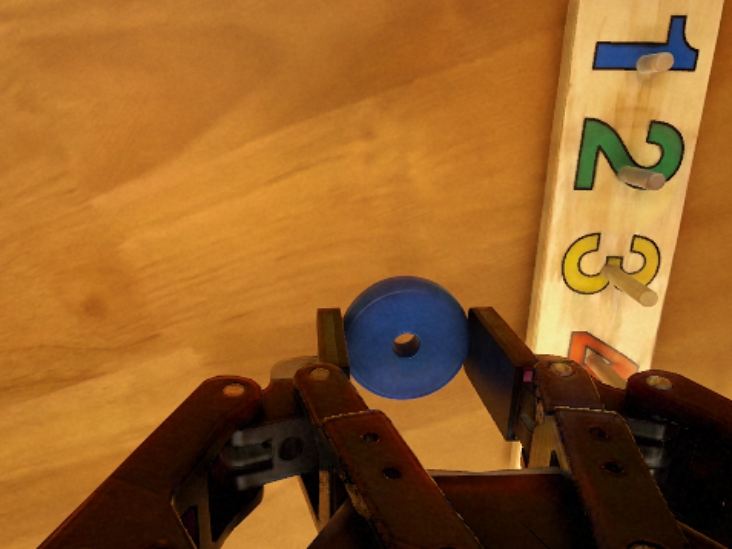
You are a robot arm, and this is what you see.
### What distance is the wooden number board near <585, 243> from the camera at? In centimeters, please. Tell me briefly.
About 24.1 cm from the camera.

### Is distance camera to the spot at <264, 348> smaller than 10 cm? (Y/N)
N

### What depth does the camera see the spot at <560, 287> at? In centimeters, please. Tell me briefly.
Close to 24.6 cm.

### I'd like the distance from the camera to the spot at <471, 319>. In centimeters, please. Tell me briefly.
Roughly 16.6 cm.

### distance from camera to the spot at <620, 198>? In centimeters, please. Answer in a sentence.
Its depth is about 23.7 cm.

